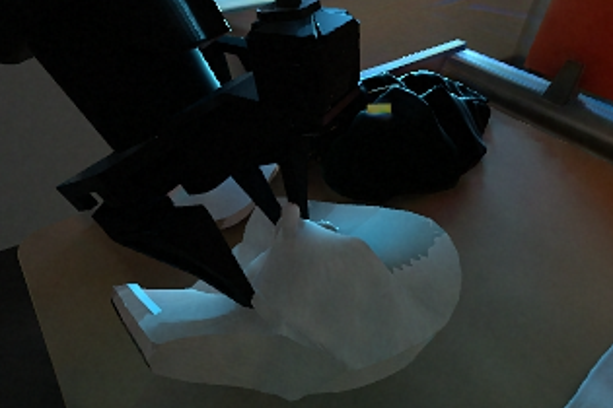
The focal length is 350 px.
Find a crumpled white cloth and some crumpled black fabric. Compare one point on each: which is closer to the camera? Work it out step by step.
Crumpled white cloth: pixel (331, 315), depth ≈ 17.8 cm
Crumpled black fabric: pixel (396, 129), depth ≈ 53.8 cm
Comparison: 17.8 < 53.8
Closer to the camera: crumpled white cloth
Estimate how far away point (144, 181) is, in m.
0.176
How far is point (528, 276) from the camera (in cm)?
49.2
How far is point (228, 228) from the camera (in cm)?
53.5
